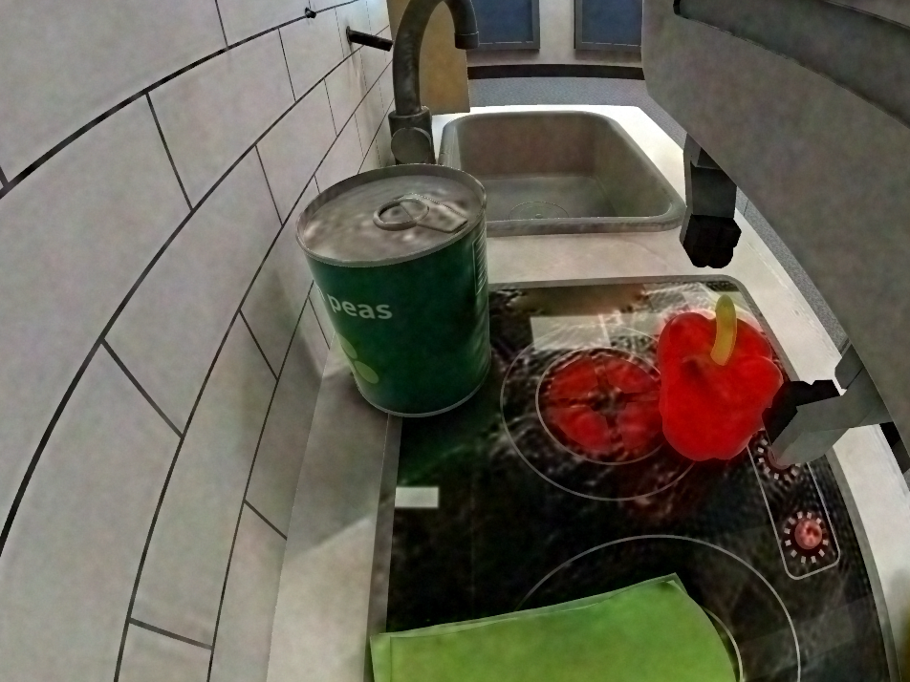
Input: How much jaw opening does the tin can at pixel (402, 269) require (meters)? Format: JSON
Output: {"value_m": 0.060}
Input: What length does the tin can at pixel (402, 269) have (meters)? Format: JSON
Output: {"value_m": 0.101}
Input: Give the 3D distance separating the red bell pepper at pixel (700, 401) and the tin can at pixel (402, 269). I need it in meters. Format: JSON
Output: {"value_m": 0.098}
